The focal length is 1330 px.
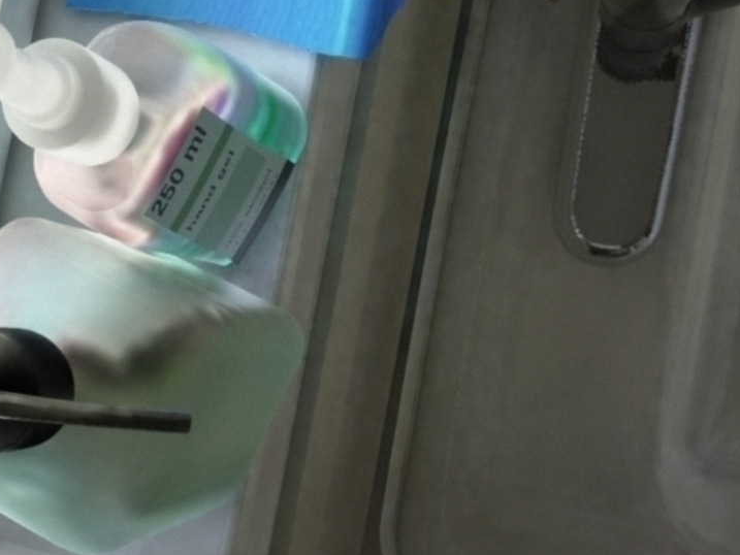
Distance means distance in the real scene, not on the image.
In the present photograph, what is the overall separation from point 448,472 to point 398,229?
0.132 metres

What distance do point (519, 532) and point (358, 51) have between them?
31.6 cm

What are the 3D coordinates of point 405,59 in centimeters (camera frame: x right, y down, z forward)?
(1.8, -11.4, 69.7)

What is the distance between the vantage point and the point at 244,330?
0.361 metres

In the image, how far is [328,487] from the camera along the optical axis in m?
0.695

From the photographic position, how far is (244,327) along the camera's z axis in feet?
1.189

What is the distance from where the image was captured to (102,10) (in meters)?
0.474

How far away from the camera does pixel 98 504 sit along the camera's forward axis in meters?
0.326

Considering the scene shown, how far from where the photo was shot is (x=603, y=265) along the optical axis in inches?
26.95

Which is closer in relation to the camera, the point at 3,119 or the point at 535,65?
the point at 3,119

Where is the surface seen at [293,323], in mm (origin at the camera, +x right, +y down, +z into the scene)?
(-25, 15, 427)

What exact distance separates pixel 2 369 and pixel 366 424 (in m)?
0.434

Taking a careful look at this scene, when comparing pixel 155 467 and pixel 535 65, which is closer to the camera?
pixel 155 467

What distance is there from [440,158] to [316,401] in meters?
0.162

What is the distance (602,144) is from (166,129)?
0.360 m

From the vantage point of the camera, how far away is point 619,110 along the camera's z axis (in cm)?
67.6

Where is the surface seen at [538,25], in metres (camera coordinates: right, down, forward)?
(0.088, -0.132, 0.696)

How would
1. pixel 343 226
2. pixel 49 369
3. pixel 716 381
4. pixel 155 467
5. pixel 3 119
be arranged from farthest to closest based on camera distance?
pixel 716 381 > pixel 343 226 > pixel 3 119 > pixel 155 467 > pixel 49 369

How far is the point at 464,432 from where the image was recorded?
2.257 ft

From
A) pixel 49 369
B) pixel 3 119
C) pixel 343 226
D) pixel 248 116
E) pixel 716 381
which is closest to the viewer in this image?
pixel 49 369

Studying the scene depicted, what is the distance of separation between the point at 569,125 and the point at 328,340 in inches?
6.73

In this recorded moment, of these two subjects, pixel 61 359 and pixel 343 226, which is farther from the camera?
pixel 343 226

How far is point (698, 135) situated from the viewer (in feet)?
2.251
